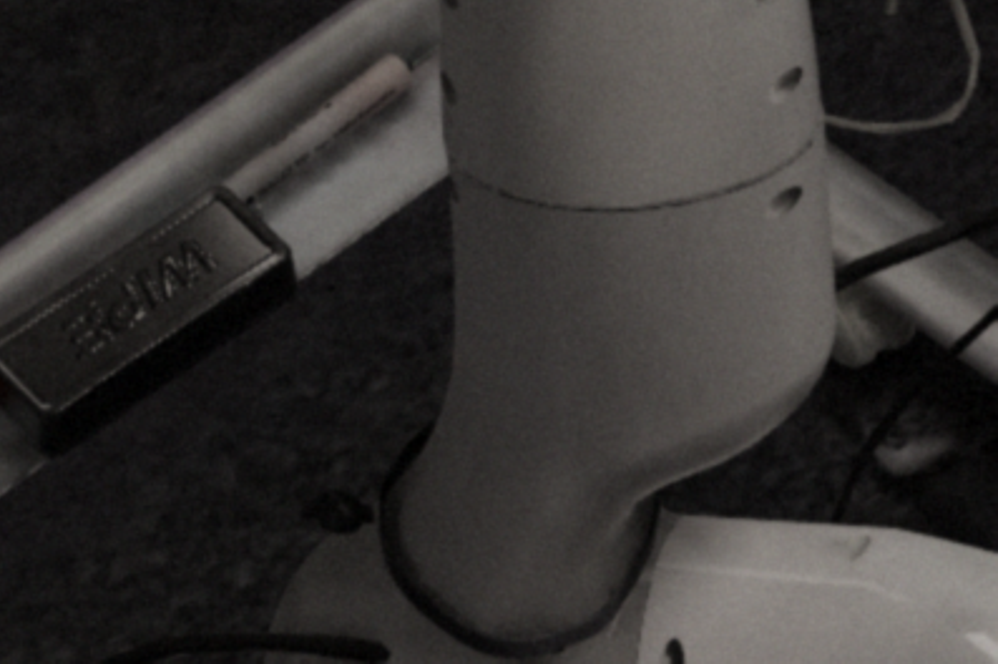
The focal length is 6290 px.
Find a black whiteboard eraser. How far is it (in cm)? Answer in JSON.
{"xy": [144, 282], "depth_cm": 249.4}
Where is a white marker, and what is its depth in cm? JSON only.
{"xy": [320, 137], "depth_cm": 257.0}
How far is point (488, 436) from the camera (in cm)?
184.1
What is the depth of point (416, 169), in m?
2.568
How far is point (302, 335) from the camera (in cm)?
358.1
